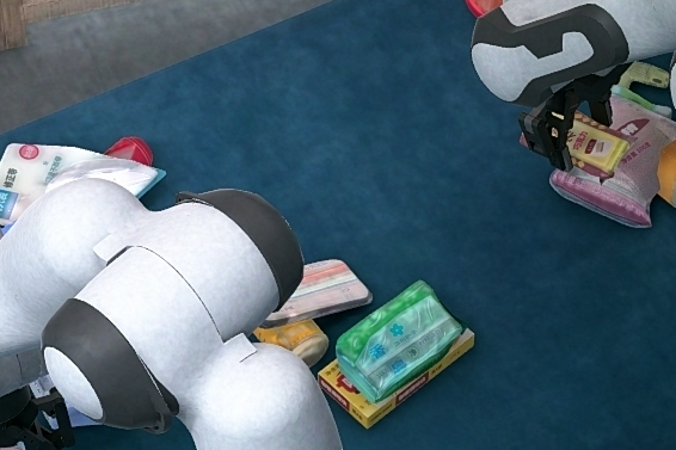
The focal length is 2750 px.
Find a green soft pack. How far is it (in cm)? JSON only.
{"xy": [393, 355], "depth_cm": 276.1}
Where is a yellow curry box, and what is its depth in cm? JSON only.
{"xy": [348, 393], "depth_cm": 278.0}
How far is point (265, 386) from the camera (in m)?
2.04
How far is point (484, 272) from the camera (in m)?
2.90
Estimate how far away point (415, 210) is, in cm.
294.4
